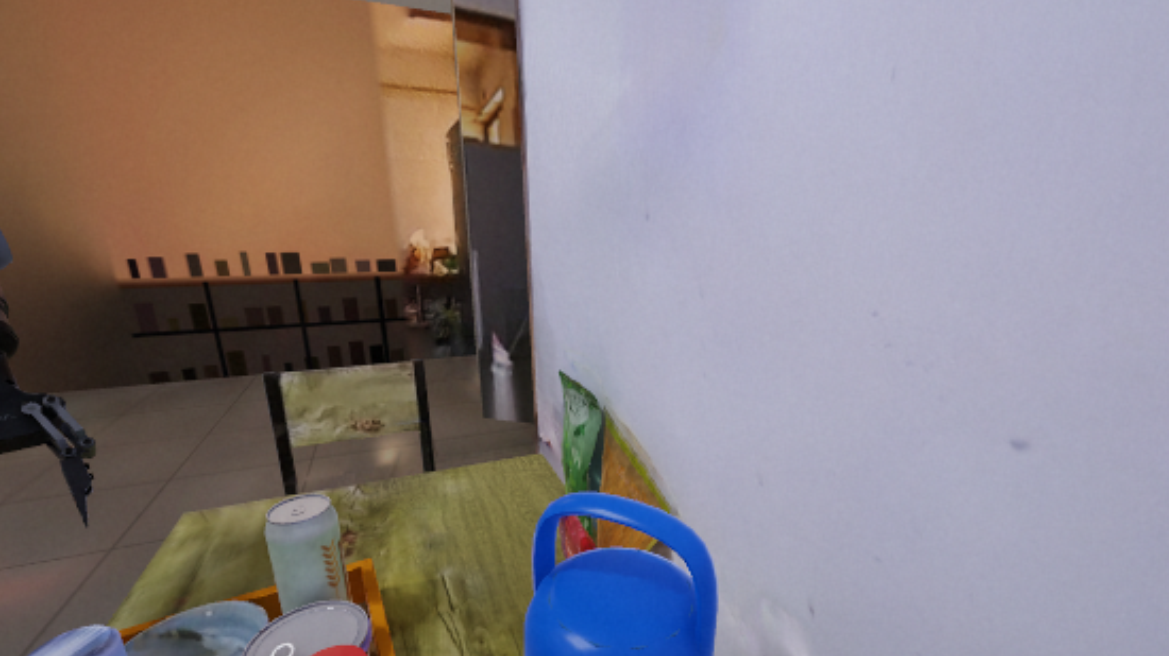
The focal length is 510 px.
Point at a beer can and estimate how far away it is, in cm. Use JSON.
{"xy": [298, 578], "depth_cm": 49.8}
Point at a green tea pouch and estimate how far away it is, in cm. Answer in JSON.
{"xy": [585, 408], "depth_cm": 68.5}
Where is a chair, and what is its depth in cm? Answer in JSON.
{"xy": [341, 415], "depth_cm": 122.7}
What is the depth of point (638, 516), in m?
0.175
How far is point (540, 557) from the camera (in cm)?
20.1
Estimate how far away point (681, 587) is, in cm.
19.4
